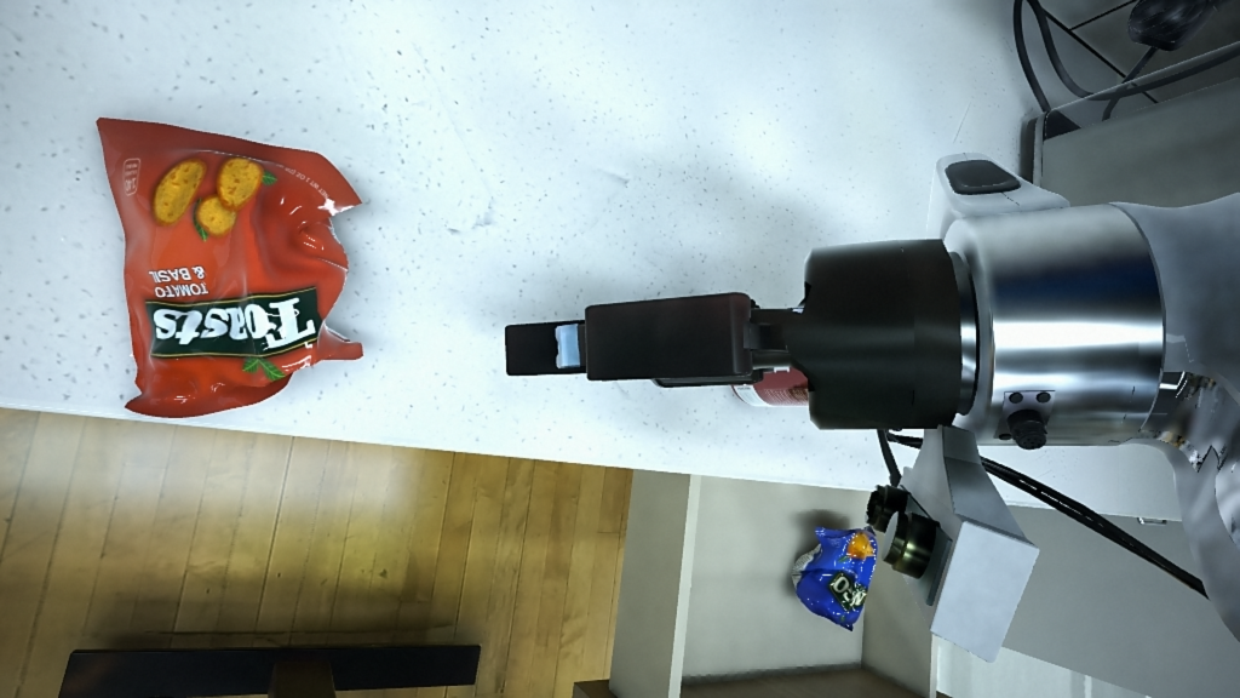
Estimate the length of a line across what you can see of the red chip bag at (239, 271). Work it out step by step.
Actual span ~ 13.6 cm
Edges: (226, 136), (253, 404)
Span in the image = sqrt((253 - 226)**2 + (404 - 136)**2) = 269 px
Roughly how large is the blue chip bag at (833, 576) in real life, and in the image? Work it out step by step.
Actual span ~ 10.9 cm
Edges: (815, 614), (856, 528)
Span in the image = sqrt((856 - 815)**2 + (614 - 528)**2) = 95 px
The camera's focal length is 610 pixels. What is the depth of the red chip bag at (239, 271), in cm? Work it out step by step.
Distance from the camera = focal length * actual span / span in the image = 610 * 13.6 / 269 = 30.8 cm
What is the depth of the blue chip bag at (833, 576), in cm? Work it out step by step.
Distance from the camera = focal length * actual span / span in the image = 610 * 10.9 / 95 = 70.0 cm
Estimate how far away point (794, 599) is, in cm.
73.2
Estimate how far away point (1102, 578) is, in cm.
135.0
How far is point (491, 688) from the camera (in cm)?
123.2
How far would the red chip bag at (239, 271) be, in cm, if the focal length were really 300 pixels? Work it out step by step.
Distance from the camera = focal length * actual span / span in the image = 300 * 13.6 / 269 = 15.2 cm
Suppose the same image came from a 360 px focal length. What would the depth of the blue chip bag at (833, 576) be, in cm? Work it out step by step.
Distance from the camera = focal length * actual span / span in the image = 360 * 10.9 / 95 = 41.3 cm
